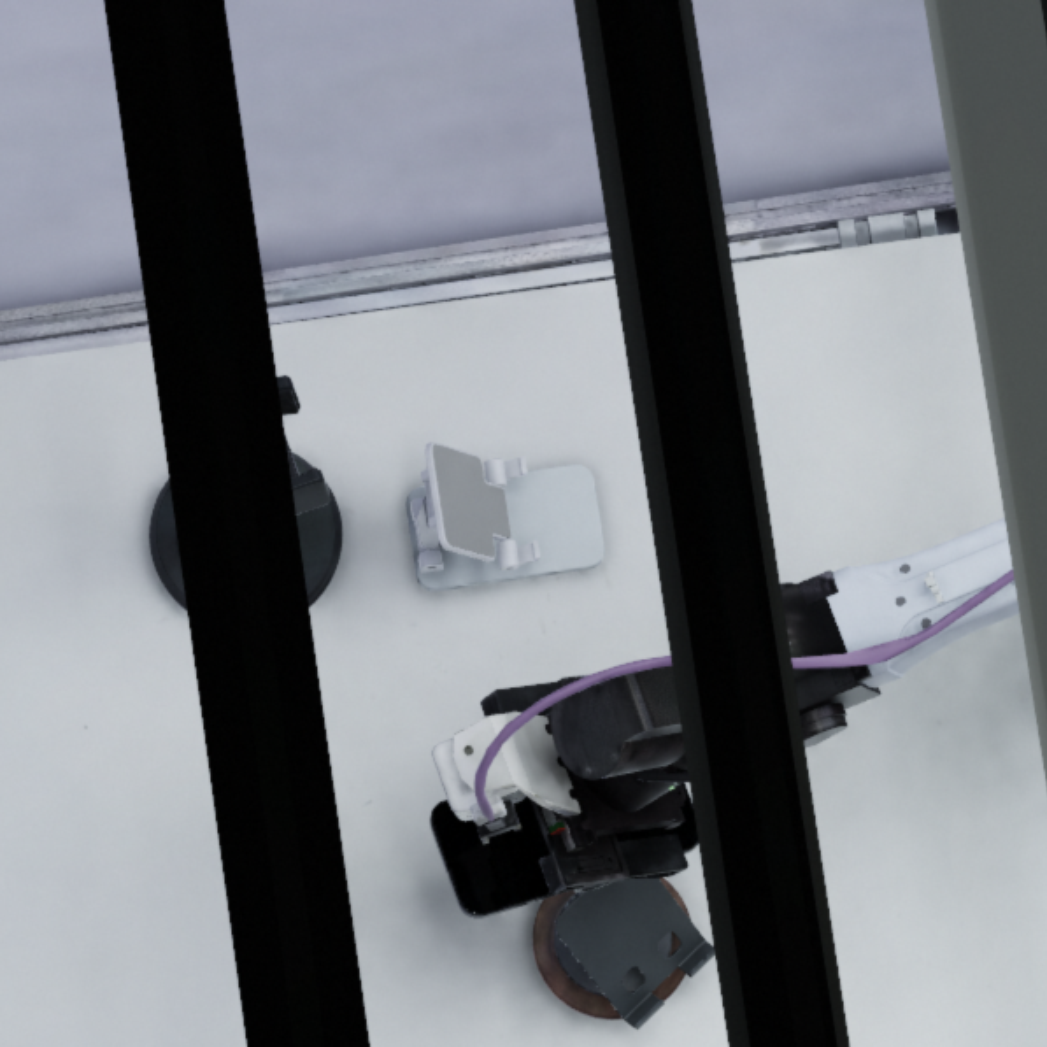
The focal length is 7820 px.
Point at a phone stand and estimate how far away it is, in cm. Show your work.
Location: (448, 523)
Edges: (408, 520), (596, 493)
Size in the image = √((596 − 408)² + (520 − 493)²) = 190 px
Real size ≈ 11.5 cm
Distance from the camera = focal length × real size ÷ size in the image = 7820 × 11.5 ÷ 190 = 473.3 cm
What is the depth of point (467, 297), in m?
4.72
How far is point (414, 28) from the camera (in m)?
4.28
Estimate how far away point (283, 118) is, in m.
4.41
